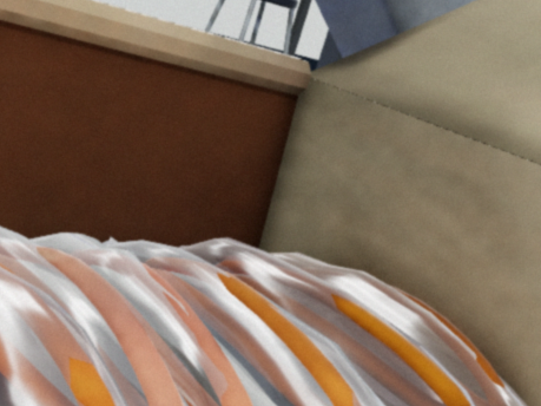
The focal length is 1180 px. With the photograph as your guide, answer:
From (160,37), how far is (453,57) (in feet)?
0.259

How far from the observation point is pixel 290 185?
31.6 cm

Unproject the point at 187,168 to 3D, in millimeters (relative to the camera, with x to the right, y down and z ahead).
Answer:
(-21, -9, 301)

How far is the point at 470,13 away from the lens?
329mm

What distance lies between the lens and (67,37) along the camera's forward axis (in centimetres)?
26.8

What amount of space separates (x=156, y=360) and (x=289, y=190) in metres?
0.125

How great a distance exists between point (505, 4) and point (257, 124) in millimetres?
81

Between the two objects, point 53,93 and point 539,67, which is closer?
point 53,93

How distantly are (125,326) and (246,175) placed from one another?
0.382 ft

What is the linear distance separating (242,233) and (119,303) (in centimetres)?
11.3

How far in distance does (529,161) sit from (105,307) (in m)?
0.103

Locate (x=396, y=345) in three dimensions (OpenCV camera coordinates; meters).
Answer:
(0.027, 0.030, 0.250)

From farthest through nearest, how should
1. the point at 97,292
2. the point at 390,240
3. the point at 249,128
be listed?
the point at 249,128, the point at 390,240, the point at 97,292

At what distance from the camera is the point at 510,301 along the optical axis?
25.9 centimetres

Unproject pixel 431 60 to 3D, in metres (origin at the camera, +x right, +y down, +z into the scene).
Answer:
(0.042, -0.037, 0.308)

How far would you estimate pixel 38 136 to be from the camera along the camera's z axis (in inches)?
10.74

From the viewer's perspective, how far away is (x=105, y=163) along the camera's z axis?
11.26 inches

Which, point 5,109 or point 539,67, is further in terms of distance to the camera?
point 539,67

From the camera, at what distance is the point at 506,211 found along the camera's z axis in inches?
10.29

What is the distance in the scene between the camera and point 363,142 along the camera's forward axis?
0.296 meters

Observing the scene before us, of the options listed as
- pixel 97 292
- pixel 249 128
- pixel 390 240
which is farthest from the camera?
pixel 249 128

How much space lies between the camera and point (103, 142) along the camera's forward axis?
11.17 inches

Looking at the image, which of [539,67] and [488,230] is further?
[539,67]
